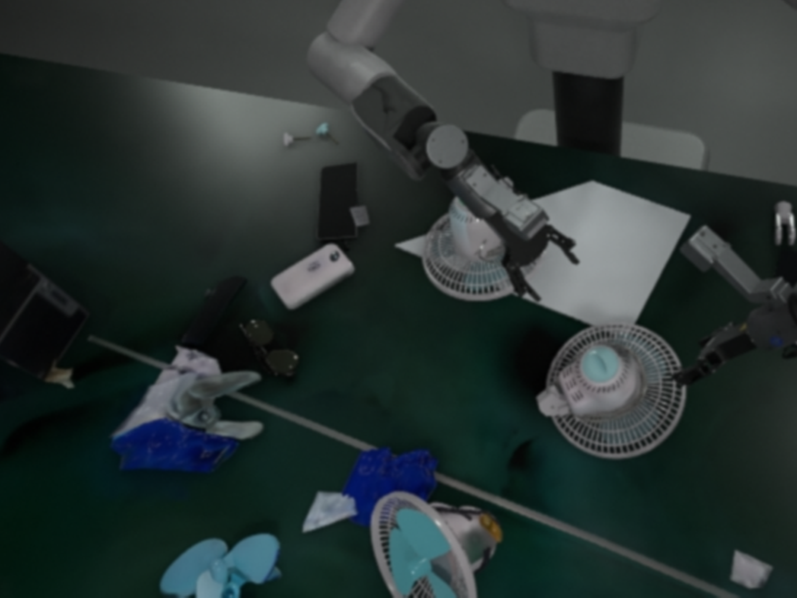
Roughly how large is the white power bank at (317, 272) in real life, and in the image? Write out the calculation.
Physical size ≈ 13.4 cm
Edge pixels: (279, 296), (345, 256)
Size in pixels = √((345 - 279)² + (296 - 256)²) = 77 px
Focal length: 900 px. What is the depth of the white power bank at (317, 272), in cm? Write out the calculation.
Distance from the camera = focal length × physical size / size in pixels = 900 × 13.4 / 77 = 156.6 cm
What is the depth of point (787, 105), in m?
2.464
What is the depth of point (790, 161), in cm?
238.6
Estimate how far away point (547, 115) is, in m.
2.271
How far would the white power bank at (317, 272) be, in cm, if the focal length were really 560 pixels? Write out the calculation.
Distance from the camera = focal length × physical size / size in pixels = 560 × 13.4 / 77 = 97.5 cm
